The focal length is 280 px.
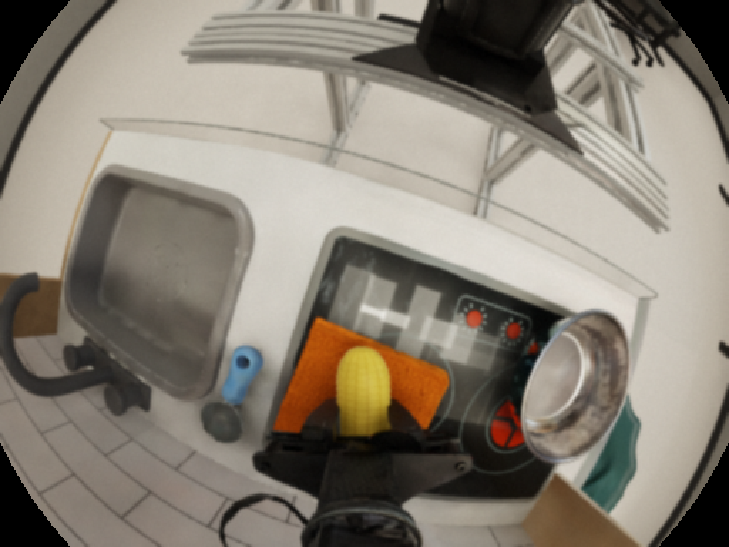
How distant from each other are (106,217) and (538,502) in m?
0.584

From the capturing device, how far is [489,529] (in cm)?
17.1

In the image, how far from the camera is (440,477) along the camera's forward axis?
0.100 metres

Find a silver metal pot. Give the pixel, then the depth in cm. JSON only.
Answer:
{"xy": [557, 422], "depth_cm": 17.6}

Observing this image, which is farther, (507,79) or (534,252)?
(534,252)

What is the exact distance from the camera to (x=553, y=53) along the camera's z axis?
0.362m

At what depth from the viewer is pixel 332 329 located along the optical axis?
18.1 cm

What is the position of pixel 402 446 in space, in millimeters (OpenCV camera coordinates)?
(17, 80, 110)

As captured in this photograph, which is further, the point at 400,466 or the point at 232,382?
the point at 232,382

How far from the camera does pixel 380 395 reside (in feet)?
0.467

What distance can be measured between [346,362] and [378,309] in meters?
0.052

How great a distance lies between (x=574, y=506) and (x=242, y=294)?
0.346 metres

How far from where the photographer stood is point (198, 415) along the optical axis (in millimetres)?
185

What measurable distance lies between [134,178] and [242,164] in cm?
12.6

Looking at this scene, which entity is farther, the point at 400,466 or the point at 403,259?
the point at 403,259

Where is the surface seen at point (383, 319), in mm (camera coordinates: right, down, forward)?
(13, 32, 188)

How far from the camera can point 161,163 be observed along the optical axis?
201mm

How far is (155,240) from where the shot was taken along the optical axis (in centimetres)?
25.0

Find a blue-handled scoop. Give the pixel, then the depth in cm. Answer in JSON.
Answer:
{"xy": [235, 388], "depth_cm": 16.8}
